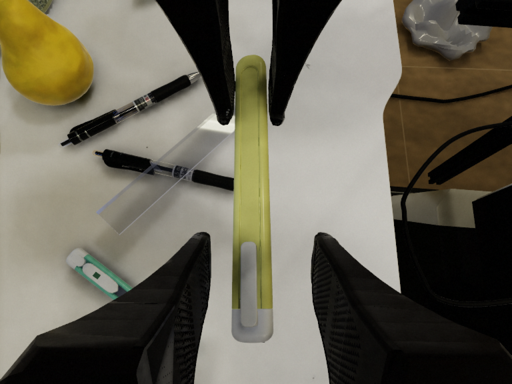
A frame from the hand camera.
- I need the approach-axis distance from the fingertips to point (x=15, y=105). I need it in cm. Reply in plain English.
- 21.4 centimetres.
- distance from camera to the yellow pear in cm? Reply in plain English.
- Roughly 26.2 centimetres from the viewpoint.
- the move, not forward, that aims the claw at the black pen at pixel (x=175, y=85) in cm? Reply in plain English.
- Shift it 7.9 centimetres to the left and 4.4 centimetres up.
- How far do the fingertips need to slide left or right to match up with the clear ruler at pixel (x=182, y=160) in cm? Reply in plain English.
- My estimate is 6.7 centimetres to the left.
- What is the two-direction offset between the gripper axis and the yellow pear in cm? Reply in plain English.
- It needs 17.1 centimetres to the left and 6.9 centimetres up.
- My fingers vs the turquoise knife at pixel (x=109, y=287): how far apart, left to right in cm? Reply in plain English.
- About 11.5 centimetres to the left, I think.
- How far off is point (x=121, y=68) from the fingertips in each gripper direction in cm? Reply in plain English.
- Go 13.9 centimetres to the left, 5.8 centimetres up and 24.4 centimetres forward.
